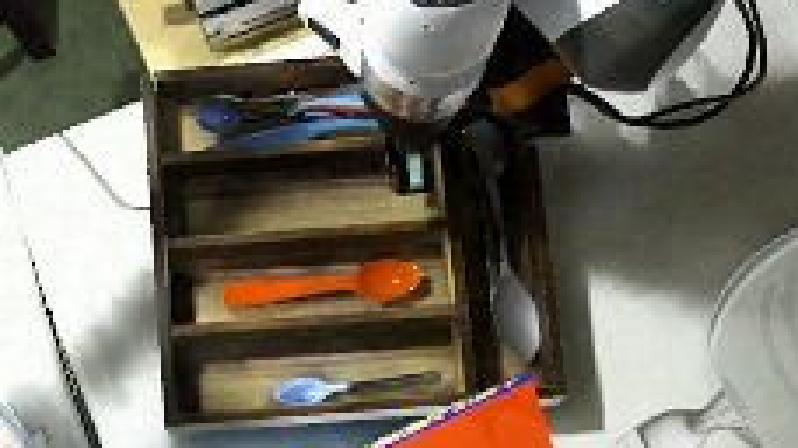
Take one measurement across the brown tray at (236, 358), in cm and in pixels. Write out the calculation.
True size: about 31.0 cm
Edges: (154, 254), (545, 222)
Size in the image = sqrt((545 - 154)^2 + (254 - 222)^2) = 392 px
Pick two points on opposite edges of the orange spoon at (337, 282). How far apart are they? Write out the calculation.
True size: about 15.6 cm
Edges: (224, 290), (419, 277)
Size in the image = sqrt((419 - 224)^2 + (290 - 277)^2) = 195 px
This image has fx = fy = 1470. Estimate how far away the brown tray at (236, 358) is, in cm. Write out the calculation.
Depth = focal length * true size / size in the image = 1470 * 31.0 / 392 = 116.2 cm
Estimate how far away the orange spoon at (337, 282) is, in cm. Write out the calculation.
Depth = focal length * true size / size in the image = 1470 * 15.6 / 195 = 117.6 cm
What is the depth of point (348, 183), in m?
1.200
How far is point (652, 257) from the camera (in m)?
1.190
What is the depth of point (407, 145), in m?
1.078
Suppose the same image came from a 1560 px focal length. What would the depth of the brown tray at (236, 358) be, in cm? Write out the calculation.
Depth = focal length * true size / size in the image = 1560 * 31.0 / 392 = 123.4 cm
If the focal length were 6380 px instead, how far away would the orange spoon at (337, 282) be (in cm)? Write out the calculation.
Depth = focal length * true size / size in the image = 6380 * 15.6 / 195 = 510.4 cm
